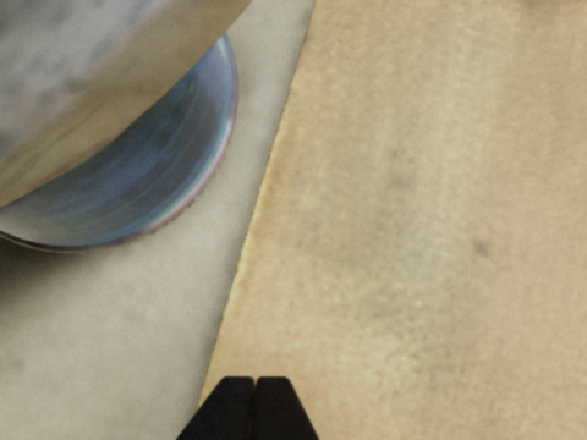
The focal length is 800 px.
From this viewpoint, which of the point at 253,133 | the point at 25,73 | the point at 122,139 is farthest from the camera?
the point at 253,133

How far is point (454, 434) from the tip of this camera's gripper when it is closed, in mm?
45

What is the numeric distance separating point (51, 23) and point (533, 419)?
9.8 centimetres

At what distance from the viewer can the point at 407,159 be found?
0.476ft

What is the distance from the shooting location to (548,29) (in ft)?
0.480

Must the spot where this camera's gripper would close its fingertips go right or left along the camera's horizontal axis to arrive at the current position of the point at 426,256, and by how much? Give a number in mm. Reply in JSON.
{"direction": "right", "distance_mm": 28}

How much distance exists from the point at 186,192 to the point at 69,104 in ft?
0.226

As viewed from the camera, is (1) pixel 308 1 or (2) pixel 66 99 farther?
(1) pixel 308 1

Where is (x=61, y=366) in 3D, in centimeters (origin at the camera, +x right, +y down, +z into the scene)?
(-4.7, 3.0, 16.5)

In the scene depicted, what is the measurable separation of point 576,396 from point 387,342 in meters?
0.033

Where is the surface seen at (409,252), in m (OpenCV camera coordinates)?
(0.020, 0.006, 0.142)

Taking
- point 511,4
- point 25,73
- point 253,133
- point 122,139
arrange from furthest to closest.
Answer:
point 253,133
point 511,4
point 122,139
point 25,73

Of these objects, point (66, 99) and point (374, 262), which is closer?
point (66, 99)

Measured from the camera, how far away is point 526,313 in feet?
0.449

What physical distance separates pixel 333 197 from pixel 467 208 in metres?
0.024

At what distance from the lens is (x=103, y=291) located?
0.550ft

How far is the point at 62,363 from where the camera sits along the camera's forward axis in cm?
16.5

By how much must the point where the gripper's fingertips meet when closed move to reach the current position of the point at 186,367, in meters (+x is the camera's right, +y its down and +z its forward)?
(-0.017, 0.005, 0.057)

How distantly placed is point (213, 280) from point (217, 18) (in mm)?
64

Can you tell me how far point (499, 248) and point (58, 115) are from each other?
0.079 m

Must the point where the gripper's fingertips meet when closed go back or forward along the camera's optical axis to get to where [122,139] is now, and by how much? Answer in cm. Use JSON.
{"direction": "forward", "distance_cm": 2.2}

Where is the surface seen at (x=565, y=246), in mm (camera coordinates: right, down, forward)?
(47, 5, 138)

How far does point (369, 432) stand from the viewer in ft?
0.448

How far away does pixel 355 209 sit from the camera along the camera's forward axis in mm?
145

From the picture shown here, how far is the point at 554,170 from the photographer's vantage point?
0.463ft

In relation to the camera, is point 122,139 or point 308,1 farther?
point 308,1

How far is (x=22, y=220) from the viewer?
14.2 cm
